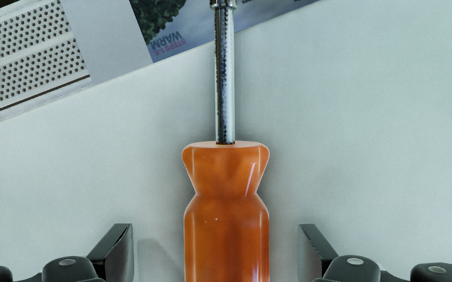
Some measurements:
The TCP, moving up or down in the tool frame to center on the point at (x=107, y=6), needs to go 13 cm up.
Right now, the point at (x=26, y=190) is 8 cm from the gripper tips.
For alignment with the point at (x=107, y=6), the direction of travel is left.
The point at (x=39, y=9) sits 32 cm from the camera.
